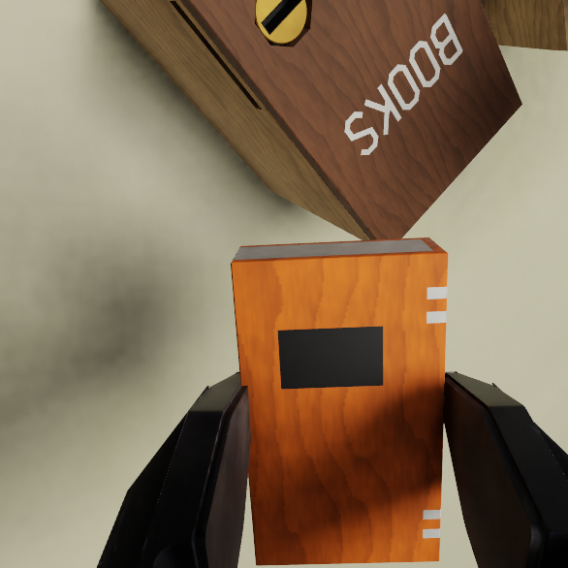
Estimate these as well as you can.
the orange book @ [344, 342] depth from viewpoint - 110 mm
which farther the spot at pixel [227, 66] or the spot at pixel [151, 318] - the spot at pixel [151, 318]
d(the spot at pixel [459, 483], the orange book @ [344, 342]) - 35 mm
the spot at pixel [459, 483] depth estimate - 106 mm
